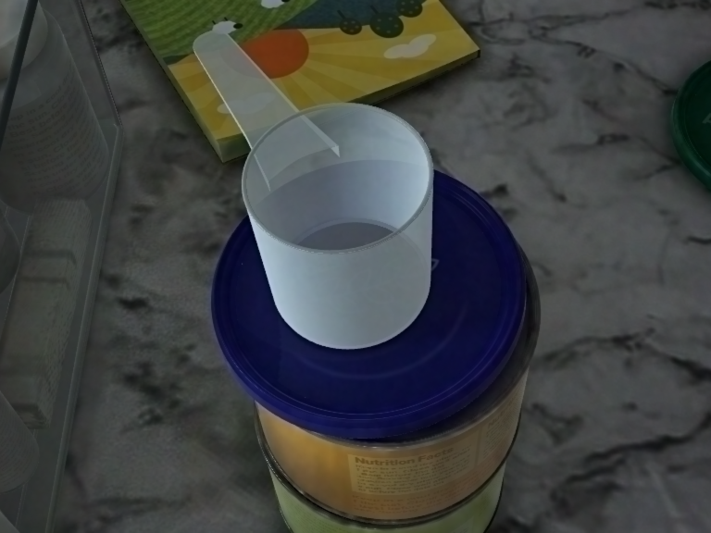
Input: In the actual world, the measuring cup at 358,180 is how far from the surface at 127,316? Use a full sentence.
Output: The distance from the measuring cup at 358,180 to the surface at 127,316 is 7.1 inches.
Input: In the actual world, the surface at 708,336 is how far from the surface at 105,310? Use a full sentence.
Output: The distance from the surface at 708,336 to the surface at 105,310 is 9.5 inches.
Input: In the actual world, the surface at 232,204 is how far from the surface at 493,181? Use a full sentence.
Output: The distance from the surface at 232,204 to the surface at 493,181 is 4.4 inches.
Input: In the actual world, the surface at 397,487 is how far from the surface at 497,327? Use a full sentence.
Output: The distance from the surface at 397,487 to the surface at 497,327 is 2.2 inches.
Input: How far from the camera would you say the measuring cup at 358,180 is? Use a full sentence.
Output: Seen from the camera, the measuring cup at 358,180 lies at a depth of 11.8 inches.
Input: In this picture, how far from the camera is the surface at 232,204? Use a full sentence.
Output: The camera is separated from the surface at 232,204 by 18.6 inches.
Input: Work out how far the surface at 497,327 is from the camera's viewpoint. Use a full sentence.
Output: The camera sees the surface at 497,327 at a depth of 11.4 inches.
